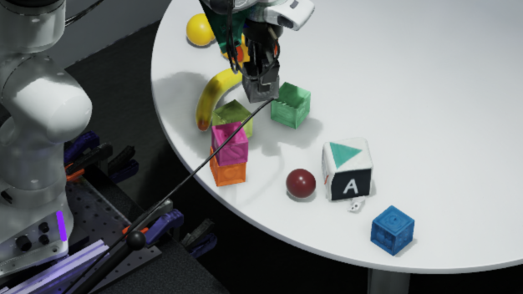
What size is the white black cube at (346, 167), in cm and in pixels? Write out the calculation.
Physical size ≈ 12.9 cm
Endpoints: (342, 139), (354, 210)
Size in pixels = sqrt((354 - 342)^2 + (210 - 139)^2) = 72 px
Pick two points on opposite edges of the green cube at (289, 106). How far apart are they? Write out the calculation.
Physical size ≈ 7.4 cm
Endpoints: (283, 124), (298, 86)
Size in pixels = sqrt((298 - 283)^2 + (124 - 86)^2) = 41 px
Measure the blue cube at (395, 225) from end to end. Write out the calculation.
Physical size ≈ 7.4 cm
Endpoints: (380, 248), (404, 213)
Size in pixels = sqrt((404 - 380)^2 + (248 - 213)^2) = 42 px
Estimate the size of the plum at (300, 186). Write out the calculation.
Physical size ≈ 5.3 cm
Endpoints: (300, 168), (300, 198)
Size in pixels = 198 - 168 = 30 px
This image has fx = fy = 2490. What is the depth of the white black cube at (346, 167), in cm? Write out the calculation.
Depth = focal length * physical size / size in pixels = 2490 * 12.9 / 72 = 446.1 cm
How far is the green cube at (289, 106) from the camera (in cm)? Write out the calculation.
Depth = focal length * physical size / size in pixels = 2490 * 7.4 / 41 = 449.4 cm
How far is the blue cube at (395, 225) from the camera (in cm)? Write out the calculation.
Depth = focal length * physical size / size in pixels = 2490 * 7.4 / 42 = 438.7 cm
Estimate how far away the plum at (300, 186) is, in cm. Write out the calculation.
Depth = focal length * physical size / size in pixels = 2490 * 5.3 / 30 = 439.9 cm
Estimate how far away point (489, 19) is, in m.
4.842
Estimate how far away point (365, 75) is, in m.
4.704
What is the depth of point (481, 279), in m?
5.328
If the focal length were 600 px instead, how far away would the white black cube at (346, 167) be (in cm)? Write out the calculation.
Depth = focal length * physical size / size in pixels = 600 * 12.9 / 72 = 107.5 cm
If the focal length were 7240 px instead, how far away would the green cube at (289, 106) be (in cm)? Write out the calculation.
Depth = focal length * physical size / size in pixels = 7240 * 7.4 / 41 = 1306.7 cm
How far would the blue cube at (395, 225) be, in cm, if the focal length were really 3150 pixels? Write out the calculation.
Depth = focal length * physical size / size in pixels = 3150 * 7.4 / 42 = 555.0 cm
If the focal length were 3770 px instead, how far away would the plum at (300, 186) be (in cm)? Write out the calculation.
Depth = focal length * physical size / size in pixels = 3770 * 5.3 / 30 = 666.0 cm
